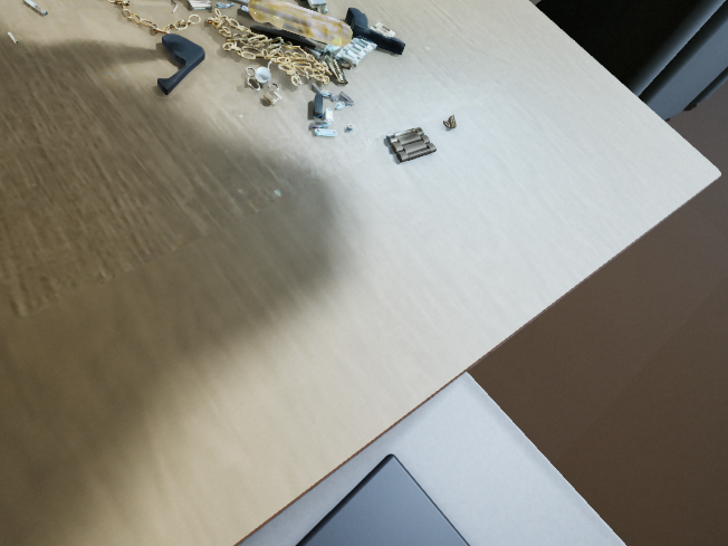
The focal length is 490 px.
### camera to pixel (619, 325) longer than camera to the long gold chain @ (293, 70)?
Yes.

### camera to the long yellow handled screwdriver @ (337, 28) longer than camera to pixel (398, 214)?
Yes.

### camera to pixel (695, 222) longer than camera to pixel (634, 188)?
Yes.

### camera to pixel (529, 520) longer than camera to pixel (184, 72)?
Yes.

### In this picture, how far from the camera is pixel (574, 491)?
45.6 centimeters.

### I need the actual distance from pixel (634, 188) to the long yellow handled screwdriver @ (337, 28), not the on-screen one.
21.8 centimeters.

### Estimate the distance that separates the long gold chain @ (293, 70) and pixel (398, 214).
10.4 centimeters.

